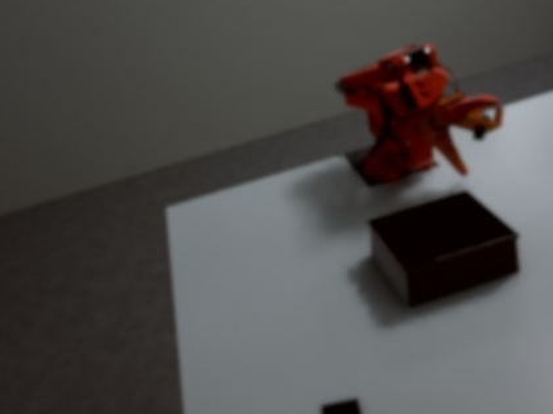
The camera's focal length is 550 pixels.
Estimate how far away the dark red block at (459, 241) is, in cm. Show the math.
Actual size ~ 14.9 cm
Edge pixels: (380, 267), (508, 225)
Apparent size = sqrt((508 - 380)**2 + (267 - 225)**2) = 135 px
Depth = focal length * actual size / apparent size = 550 * 14.9 / 135 = 60.7 cm
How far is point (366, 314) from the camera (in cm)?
61.3
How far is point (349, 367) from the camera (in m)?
0.557
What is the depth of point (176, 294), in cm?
72.1
